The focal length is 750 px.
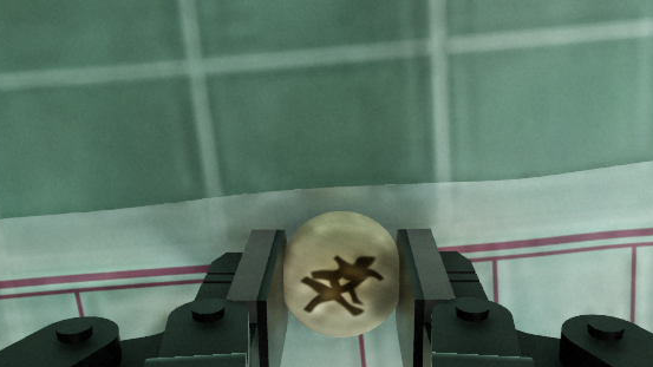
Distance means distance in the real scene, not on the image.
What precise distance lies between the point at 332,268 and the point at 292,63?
0.042 meters

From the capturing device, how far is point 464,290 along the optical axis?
0.131 m

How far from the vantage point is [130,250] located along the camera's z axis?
0.161 meters

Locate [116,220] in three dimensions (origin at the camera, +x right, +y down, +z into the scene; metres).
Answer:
(-0.045, 0.008, 0.159)

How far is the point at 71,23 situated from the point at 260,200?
0.169ft

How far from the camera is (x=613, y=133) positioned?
6.01 inches

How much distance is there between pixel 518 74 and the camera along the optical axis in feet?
0.491

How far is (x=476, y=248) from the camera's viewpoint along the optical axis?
0.523 ft

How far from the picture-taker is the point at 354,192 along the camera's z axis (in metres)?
0.157

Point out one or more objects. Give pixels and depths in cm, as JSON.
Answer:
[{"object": "xiangqi soldier", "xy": [350, 247], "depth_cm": 14.7}]

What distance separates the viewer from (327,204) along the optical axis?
0.157 m

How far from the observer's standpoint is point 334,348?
0.548 ft

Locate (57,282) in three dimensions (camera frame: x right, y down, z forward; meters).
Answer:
(-0.059, 0.022, 0.164)

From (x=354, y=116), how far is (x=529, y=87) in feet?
0.118

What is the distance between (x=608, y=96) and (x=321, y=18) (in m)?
0.060
